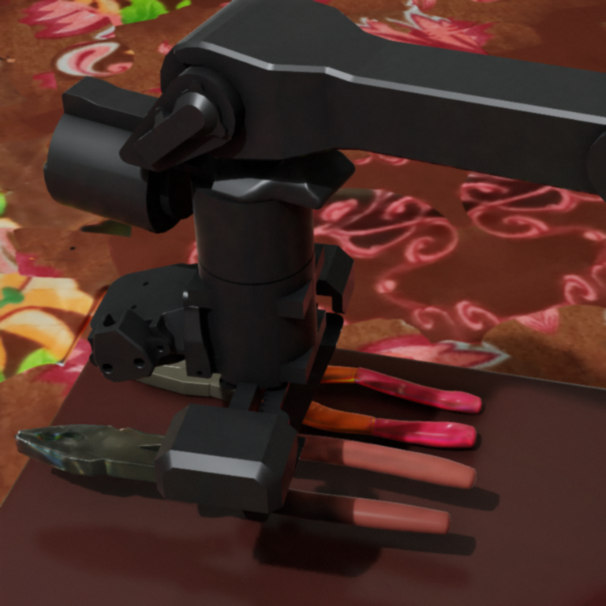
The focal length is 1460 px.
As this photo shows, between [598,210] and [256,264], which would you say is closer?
[256,264]

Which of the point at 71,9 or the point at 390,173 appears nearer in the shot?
the point at 390,173

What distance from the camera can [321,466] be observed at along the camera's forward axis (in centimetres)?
85.8

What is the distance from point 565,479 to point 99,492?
0.270m

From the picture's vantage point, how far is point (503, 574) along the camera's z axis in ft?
2.585

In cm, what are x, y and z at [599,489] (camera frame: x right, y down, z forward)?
(17.0, 10.7, 83.7)

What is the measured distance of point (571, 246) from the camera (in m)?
1.189

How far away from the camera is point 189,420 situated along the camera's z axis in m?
0.694

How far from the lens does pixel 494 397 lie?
2.964ft

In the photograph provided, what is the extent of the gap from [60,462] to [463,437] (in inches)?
9.21

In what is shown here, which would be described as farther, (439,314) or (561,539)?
(439,314)

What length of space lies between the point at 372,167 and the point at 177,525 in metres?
0.545

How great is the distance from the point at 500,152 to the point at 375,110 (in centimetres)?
5.6

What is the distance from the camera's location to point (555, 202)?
124.1 centimetres

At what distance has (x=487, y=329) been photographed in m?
1.106

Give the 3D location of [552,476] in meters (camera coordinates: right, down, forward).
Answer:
(0.145, 0.101, 0.847)

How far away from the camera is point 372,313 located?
112.5cm
